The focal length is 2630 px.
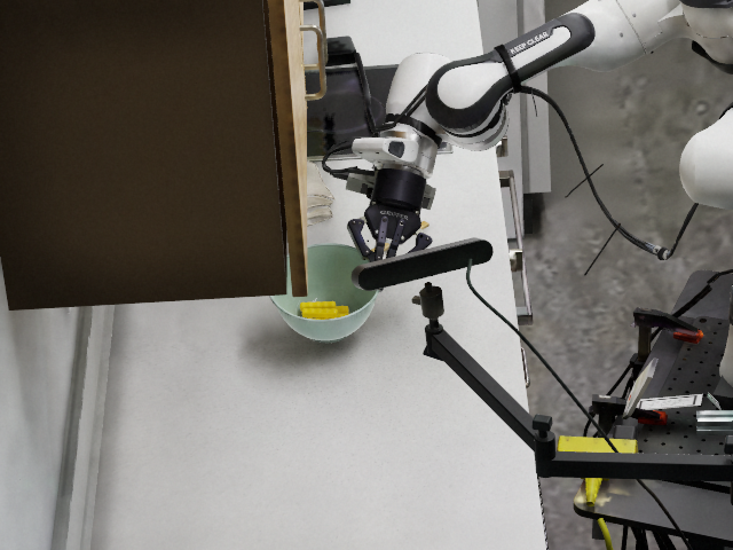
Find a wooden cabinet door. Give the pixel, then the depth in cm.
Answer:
[292,142], 298.0 cm

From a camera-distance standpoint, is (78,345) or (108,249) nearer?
(108,249)

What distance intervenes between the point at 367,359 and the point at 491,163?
573 mm

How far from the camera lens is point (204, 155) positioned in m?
2.992

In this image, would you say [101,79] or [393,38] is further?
[393,38]

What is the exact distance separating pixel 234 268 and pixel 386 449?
65.4 centimetres

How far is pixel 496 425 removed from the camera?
12.098 ft

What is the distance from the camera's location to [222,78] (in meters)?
2.938

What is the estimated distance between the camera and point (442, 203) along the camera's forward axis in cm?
418.4

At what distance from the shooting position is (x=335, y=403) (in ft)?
12.305

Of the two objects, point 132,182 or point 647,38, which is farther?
point 647,38

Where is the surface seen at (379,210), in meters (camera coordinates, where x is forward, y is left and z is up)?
(3.813, -0.019, 0.094)

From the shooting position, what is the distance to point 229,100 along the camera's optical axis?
295.3 centimetres

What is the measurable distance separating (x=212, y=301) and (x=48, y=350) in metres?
0.577

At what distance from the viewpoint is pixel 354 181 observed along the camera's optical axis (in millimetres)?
3898

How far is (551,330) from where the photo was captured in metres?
5.415

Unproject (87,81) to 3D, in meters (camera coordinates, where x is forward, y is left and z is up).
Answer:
(2.936, 0.311, 0.215)

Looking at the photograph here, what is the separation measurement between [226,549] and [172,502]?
0.131 meters
